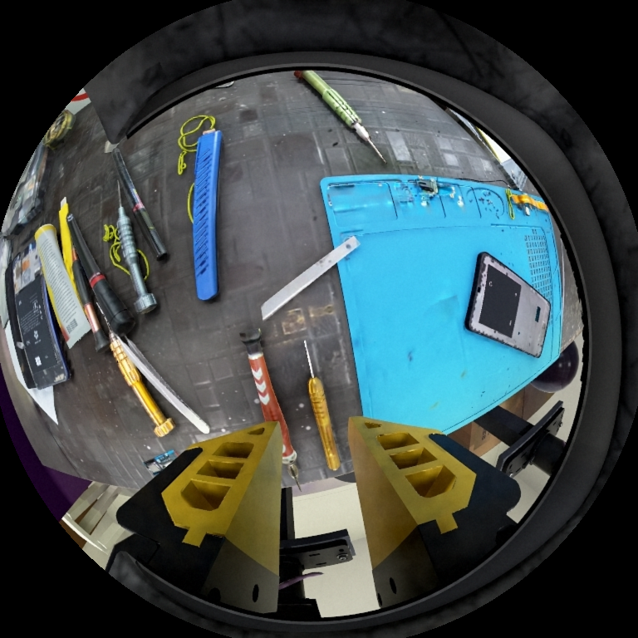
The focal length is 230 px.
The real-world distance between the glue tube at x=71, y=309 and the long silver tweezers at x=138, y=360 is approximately 9.7 cm.
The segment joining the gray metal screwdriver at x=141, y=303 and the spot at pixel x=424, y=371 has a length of 22.0 cm.
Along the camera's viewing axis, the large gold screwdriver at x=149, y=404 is 13.3 cm out.
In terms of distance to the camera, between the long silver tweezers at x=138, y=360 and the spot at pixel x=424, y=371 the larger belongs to the spot at pixel x=424, y=371.
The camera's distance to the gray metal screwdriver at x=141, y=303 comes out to 12.3 cm.
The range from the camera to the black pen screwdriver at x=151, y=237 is 12.3 cm.
